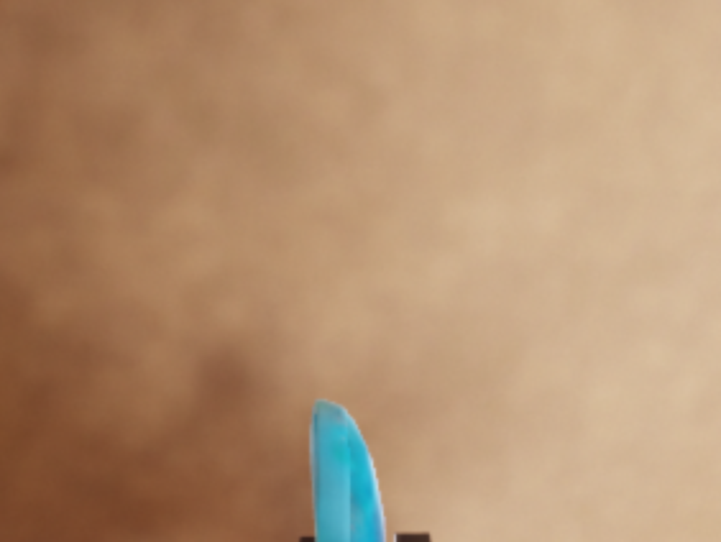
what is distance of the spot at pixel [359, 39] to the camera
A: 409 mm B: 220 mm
B

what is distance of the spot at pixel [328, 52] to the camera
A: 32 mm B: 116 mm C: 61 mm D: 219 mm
D

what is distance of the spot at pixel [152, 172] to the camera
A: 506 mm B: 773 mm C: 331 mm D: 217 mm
D

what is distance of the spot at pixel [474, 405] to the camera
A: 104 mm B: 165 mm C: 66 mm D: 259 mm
D

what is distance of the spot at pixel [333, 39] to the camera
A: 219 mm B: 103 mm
A

